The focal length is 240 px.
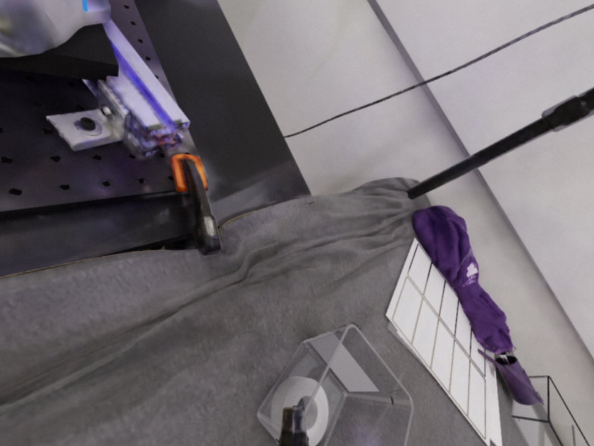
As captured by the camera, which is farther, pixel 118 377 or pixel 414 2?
pixel 414 2

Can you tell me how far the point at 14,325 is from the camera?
5.41 inches

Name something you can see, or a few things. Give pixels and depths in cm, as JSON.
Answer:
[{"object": "purple folded umbrella", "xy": [453, 264], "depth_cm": 48.0}, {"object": "white label sheets", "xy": [425, 311], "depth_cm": 42.3}]

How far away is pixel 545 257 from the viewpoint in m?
0.508

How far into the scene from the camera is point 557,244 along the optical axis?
1.610 feet

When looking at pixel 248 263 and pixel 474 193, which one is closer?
pixel 248 263

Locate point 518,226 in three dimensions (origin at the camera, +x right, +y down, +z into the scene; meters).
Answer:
(0.482, 0.008, 0.527)

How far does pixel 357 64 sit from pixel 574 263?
2.271ft

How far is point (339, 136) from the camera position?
791 millimetres

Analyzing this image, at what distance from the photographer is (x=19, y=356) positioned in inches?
5.38

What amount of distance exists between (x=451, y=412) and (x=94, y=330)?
1.563ft

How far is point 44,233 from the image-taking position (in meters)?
0.176

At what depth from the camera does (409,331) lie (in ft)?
1.230

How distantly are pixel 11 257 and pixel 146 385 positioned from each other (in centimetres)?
12.7

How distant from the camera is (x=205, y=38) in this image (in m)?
0.364

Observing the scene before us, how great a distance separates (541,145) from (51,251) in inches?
29.40

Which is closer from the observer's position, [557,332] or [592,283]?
[592,283]

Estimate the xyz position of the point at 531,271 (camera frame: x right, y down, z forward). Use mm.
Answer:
(514, 107, 530)
